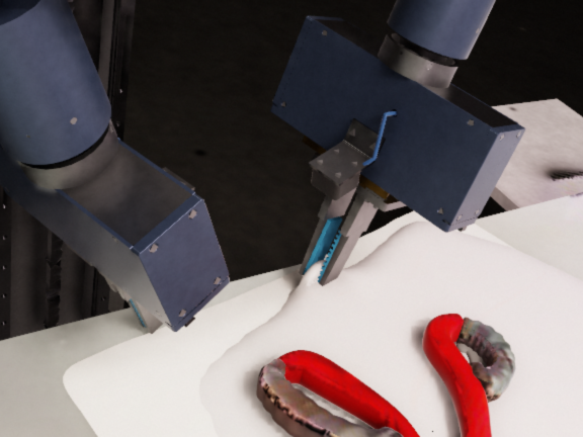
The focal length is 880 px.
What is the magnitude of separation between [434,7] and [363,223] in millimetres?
162

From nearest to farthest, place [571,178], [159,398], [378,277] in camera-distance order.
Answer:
[159,398]
[378,277]
[571,178]

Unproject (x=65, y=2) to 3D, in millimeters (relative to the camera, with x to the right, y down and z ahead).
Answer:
(-99, -95, 386)

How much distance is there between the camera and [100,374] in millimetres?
540

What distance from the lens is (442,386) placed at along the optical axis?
1.879 feet

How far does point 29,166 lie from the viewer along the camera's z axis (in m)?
0.434

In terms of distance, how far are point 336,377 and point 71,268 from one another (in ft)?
1.967

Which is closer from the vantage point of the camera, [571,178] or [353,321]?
[353,321]

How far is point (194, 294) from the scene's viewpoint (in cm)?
46.3

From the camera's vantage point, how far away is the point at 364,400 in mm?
526

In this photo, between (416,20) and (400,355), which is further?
(400,355)

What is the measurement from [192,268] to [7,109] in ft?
0.393

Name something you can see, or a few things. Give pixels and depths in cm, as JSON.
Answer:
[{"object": "red handled scissors", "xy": [297, 415], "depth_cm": 50.5}]

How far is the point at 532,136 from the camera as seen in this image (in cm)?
182.6

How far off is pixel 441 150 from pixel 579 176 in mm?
1255

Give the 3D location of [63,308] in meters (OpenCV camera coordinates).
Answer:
(-0.281, 0.110, 1.086)

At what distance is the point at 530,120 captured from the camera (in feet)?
6.198

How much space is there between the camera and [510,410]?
565 mm
